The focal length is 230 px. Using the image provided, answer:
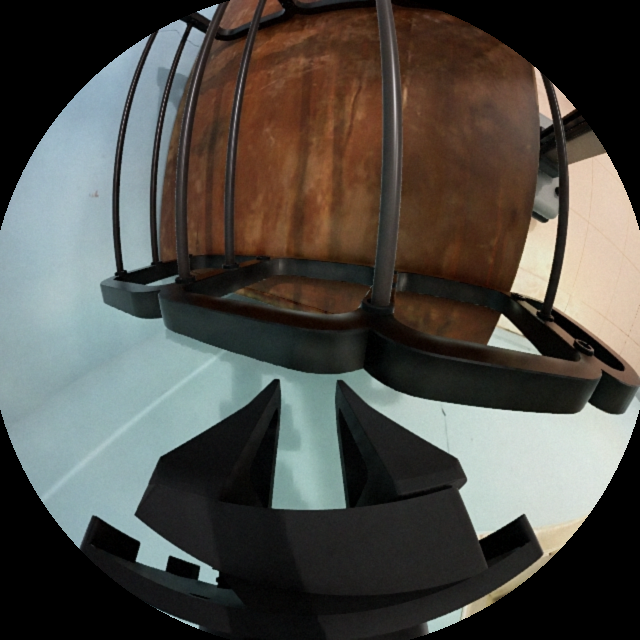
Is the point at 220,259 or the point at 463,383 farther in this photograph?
the point at 220,259

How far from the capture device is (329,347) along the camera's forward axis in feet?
0.308

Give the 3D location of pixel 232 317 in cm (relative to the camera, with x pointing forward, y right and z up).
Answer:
(10.2, -4.1, 0.1)

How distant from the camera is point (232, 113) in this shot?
14.7 cm

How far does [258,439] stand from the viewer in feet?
0.210

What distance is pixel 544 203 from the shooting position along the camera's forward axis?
475 mm

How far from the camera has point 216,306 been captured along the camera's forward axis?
0.111 meters

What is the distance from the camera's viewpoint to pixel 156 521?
2.4cm

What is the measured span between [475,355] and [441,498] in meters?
0.061

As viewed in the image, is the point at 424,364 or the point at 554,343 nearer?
the point at 424,364

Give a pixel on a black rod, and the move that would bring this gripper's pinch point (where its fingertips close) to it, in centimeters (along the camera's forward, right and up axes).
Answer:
(393, 126), offset (-3.7, 4.1, 12.7)

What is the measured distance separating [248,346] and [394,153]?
11.6 cm

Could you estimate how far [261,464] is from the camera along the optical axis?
0.082 meters

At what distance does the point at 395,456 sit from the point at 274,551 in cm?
3.5

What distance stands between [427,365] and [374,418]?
29mm

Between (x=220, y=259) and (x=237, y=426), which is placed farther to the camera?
(x=220, y=259)

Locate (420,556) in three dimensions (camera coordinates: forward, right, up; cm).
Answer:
(2.2, 1.8, -4.2)

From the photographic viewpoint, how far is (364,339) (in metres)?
0.097
